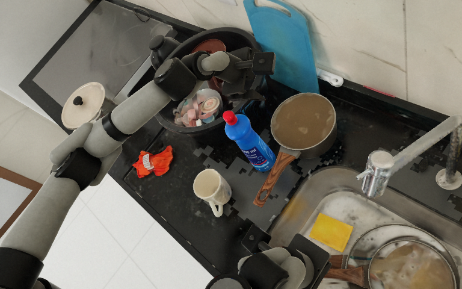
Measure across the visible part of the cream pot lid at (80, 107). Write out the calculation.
Physical span ≈ 18.4 cm
Edge pixels: (65, 126), (101, 84)
Span in pixels = √((101 - 65)² + (126 - 84)²) = 55 px
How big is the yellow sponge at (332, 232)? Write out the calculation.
Physical span ≈ 10.3 cm
Edge pixels: (313, 225), (348, 239)
Span in pixels = √((348 - 313)² + (239 - 225)²) = 38 px
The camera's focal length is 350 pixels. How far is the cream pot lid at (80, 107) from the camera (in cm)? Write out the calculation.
Distance = focal length × physical span / span in pixels = 350 × 18.4 / 55 = 117.1 cm
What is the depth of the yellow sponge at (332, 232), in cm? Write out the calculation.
Distance = focal length × physical span / span in pixels = 350 × 10.3 / 38 = 94.9 cm
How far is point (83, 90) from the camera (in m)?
1.23
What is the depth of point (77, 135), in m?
0.71
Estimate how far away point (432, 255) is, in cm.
86.0
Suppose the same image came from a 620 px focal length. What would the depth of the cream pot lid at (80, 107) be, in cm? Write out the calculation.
Distance = focal length × physical span / span in pixels = 620 × 18.4 / 55 = 207.4 cm
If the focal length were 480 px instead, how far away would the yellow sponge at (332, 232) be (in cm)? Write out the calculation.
Distance = focal length × physical span / span in pixels = 480 × 10.3 / 38 = 130.1 cm
